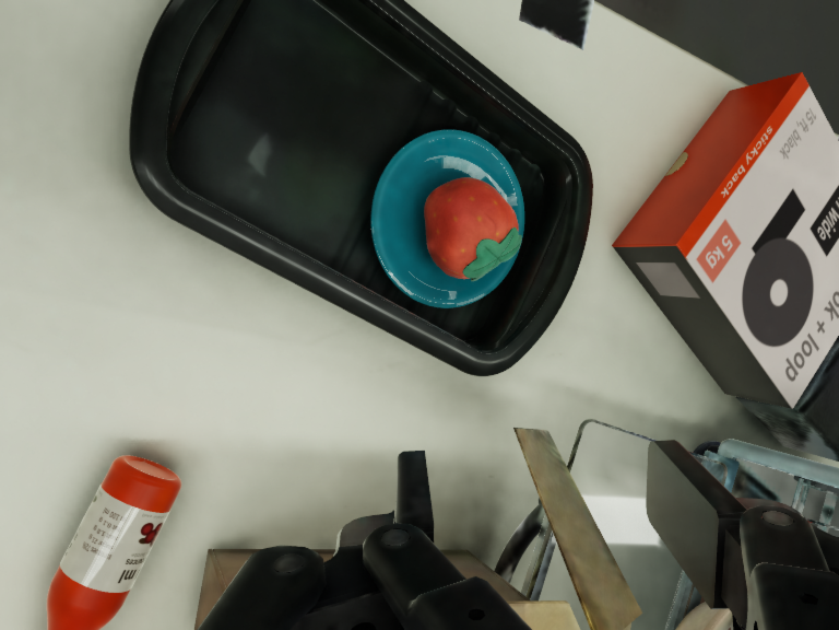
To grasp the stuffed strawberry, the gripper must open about 49 millimeters.
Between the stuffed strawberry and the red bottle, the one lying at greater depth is the stuffed strawberry.
